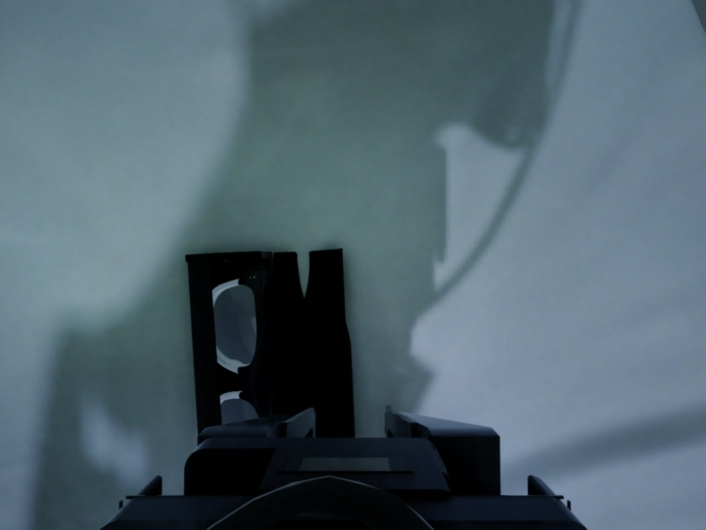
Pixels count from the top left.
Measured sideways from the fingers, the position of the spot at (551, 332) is 13.3 centimetres right.
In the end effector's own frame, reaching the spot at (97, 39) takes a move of 17.0 centimetres left, 23.9 centimetres up and 2.8 centimetres forward.
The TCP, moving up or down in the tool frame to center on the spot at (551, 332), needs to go 4.2 centimetres up.
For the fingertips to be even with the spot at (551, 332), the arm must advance 2.9 centimetres.
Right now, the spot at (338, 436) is 3.1 centimetres from the gripper tips.
